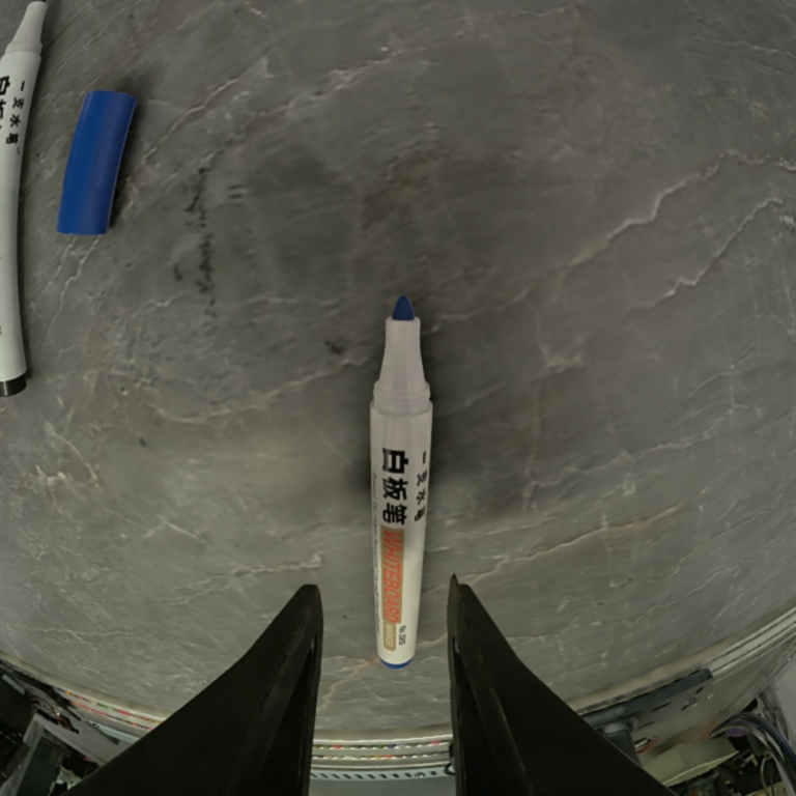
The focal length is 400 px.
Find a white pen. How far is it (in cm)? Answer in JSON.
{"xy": [403, 420], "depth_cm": 8.1}
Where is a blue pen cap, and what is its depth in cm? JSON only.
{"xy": [91, 215], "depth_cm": 6.5}
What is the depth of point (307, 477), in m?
0.10
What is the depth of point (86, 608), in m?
0.14
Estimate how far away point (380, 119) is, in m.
0.07
